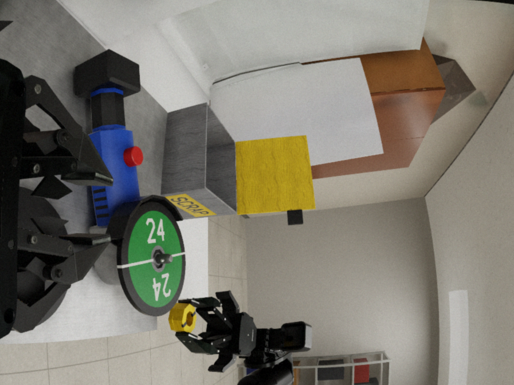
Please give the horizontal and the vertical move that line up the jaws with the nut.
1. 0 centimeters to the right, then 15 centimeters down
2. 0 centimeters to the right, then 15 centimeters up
1
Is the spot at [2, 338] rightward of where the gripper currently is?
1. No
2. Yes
1
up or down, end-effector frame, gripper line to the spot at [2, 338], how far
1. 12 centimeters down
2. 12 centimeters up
1
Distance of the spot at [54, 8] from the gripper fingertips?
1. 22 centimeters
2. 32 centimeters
2
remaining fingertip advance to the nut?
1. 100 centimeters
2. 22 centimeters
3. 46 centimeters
2
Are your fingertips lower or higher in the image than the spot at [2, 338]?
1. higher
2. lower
1
